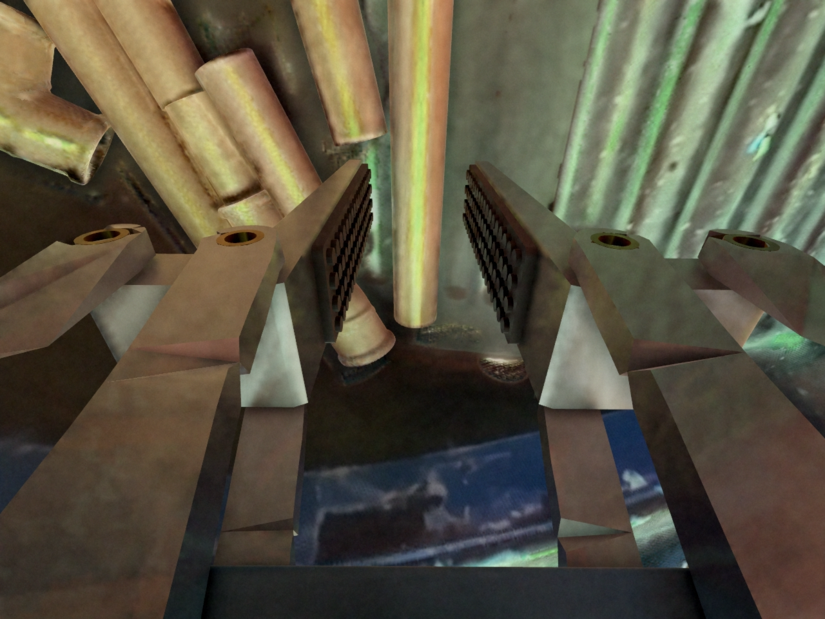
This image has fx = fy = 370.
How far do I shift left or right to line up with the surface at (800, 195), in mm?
Should be 154 millimeters right.

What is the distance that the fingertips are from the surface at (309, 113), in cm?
My estimate: 5.2 centimeters.

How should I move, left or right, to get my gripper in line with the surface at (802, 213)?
Looks like right.

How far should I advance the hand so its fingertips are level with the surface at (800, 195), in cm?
2.2 centimeters.

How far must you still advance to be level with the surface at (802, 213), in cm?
2.2 centimeters ahead.

